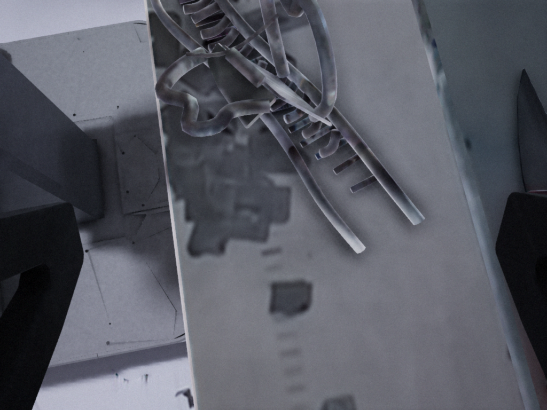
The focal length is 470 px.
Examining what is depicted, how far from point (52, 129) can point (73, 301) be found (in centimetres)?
23.9

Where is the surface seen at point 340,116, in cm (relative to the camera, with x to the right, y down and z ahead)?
(1.9, -2.5, 13.1)

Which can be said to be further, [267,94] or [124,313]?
[124,313]

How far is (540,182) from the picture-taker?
0.147m

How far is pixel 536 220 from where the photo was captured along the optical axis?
0.084 m

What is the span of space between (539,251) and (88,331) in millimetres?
638

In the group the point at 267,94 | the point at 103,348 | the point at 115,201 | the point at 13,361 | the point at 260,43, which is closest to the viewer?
the point at 13,361

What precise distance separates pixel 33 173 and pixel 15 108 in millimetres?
67

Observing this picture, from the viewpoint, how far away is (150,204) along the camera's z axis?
2.189 ft

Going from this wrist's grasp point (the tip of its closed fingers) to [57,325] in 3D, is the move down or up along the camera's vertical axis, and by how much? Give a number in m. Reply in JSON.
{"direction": "down", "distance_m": 0.019}

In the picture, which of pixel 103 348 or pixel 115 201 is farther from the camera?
pixel 115 201

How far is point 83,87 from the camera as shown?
0.714m

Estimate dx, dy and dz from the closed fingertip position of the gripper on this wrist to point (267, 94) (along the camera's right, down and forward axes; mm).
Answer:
(-5, -33, 21)

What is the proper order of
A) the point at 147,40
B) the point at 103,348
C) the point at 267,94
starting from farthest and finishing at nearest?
the point at 147,40
the point at 103,348
the point at 267,94

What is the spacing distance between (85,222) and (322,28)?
62.7 centimetres

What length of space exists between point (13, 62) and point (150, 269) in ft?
1.302

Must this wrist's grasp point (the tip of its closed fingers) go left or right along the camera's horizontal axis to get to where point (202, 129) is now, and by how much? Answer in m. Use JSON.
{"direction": "left", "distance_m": 0.020}

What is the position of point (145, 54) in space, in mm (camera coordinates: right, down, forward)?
(-199, -234, 725)

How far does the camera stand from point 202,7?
15.7 cm

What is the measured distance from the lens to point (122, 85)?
0.713 meters

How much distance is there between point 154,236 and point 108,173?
0.389 ft

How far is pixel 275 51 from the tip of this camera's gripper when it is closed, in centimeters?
5.5

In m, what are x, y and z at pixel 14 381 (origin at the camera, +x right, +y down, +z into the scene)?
(-0.042, 0.029, 0.076)

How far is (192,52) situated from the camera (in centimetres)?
12.1

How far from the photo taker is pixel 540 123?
0.497 ft

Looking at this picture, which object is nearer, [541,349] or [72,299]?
[541,349]

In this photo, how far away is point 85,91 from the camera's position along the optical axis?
0.712 meters
